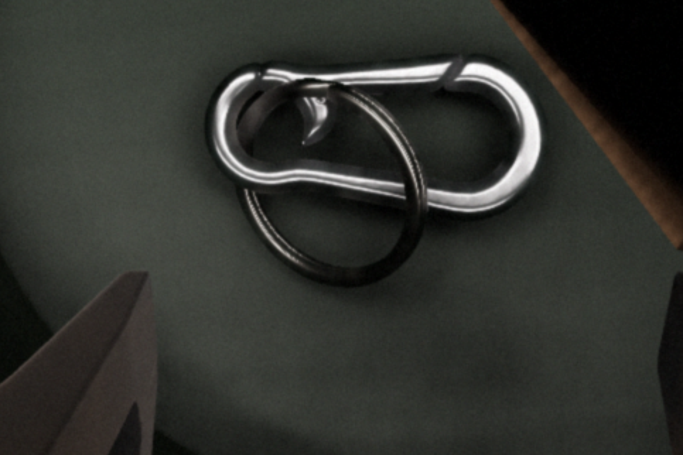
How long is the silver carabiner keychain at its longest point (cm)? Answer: Looks like 4.3 cm.
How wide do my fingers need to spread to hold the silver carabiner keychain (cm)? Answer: 3.0 cm, roughly.
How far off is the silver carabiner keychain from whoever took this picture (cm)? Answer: The camera is 16.8 cm from the silver carabiner keychain.
